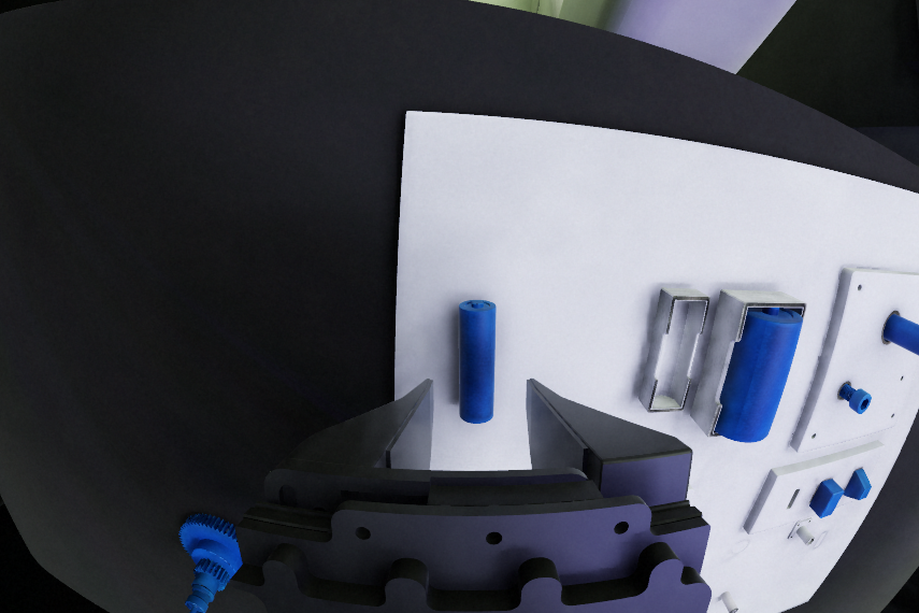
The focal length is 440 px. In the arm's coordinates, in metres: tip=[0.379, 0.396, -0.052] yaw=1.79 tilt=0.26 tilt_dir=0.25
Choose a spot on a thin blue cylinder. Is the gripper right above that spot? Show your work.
Thin blue cylinder: pixel (478, 346)
Where the gripper would land: (478, 376)
Offset right in the picture ~ 0.000 m
Offset up in the picture ~ 0.012 m
Picture right, in the arm's axes = (cos(yaw), sin(yaw)) = (cos(1.79), sin(1.79)) = (-0.217, 0.976)
Picture up, in the arm's axes = (-sin(yaw), cos(yaw)) = (-0.976, -0.217)
Move = offset right * picture right + offset up * picture up = 0.000 * (-0.217, 0.976) + 0.012 * (-0.976, -0.217) = (-0.012, -0.003) m
Goal = tip + move = (0.379, 0.396) + (-0.012, -0.003) = (0.367, 0.393) m
Distance to move = sqrt((-0.012)**2 + (-0.003)**2) = 0.012 m
Lined up (within 0.02 m)? 0.012 < 0.02, so yes
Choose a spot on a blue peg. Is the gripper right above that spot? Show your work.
Blue peg: pixel (903, 331)
Where the gripper would land: (478, 376)
Offset right in the picture ~ 0.239 m
Offset up in the picture ~ 0.003 m
Picture right, in the arm's axes = (cos(yaw), sin(yaw)) = (cos(1.79), sin(1.79)) = (-0.217, 0.976)
Picture up, in the arm's axes = (-sin(yaw), cos(yaw)) = (-0.976, -0.217)
Move = offset right * picture right + offset up * picture up = 0.239 * (-0.217, 0.976) + 0.003 * (-0.976, -0.217) = (-0.055, 0.233) m
Goal = tip + move = (0.379, 0.396) + (-0.055, 0.233) = (0.324, 0.629) m
Distance to move = sqrt((-0.055)**2 + 0.233**2) = 0.239 m
Lined up (within 0.02 m)? 0.239 >= 0.02, so no
